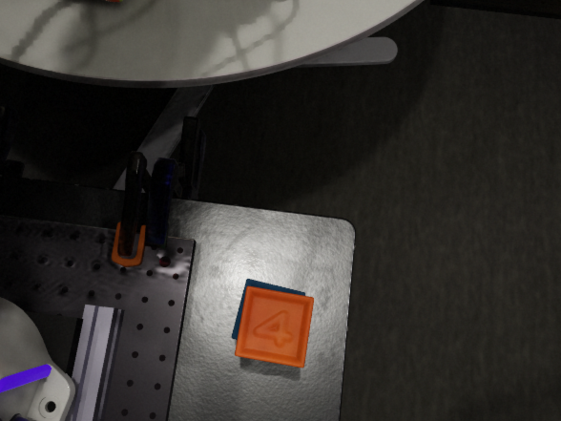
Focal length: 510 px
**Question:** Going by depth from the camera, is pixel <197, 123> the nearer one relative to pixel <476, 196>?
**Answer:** yes

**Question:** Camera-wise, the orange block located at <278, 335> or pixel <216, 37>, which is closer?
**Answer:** The orange block located at <278, 335>, I think.

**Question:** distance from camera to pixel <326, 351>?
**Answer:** 49.2 centimetres from the camera.

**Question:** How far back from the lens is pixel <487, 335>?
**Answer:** I'd estimate 123.2 centimetres.

